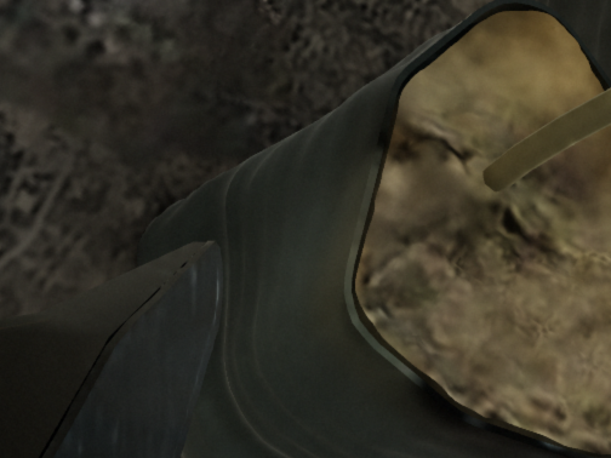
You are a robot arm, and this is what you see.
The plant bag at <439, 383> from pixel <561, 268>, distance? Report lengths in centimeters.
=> roughly 3.8 centimeters
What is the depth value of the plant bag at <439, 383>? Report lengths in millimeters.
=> roughly 294 millimeters
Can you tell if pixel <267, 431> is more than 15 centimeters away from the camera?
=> yes
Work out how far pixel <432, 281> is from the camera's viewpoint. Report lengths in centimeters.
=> roughly 30.4 centimeters
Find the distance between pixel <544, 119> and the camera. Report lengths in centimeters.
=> roughly 32.5 centimeters
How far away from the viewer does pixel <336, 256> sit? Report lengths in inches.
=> roughly 12.1 inches
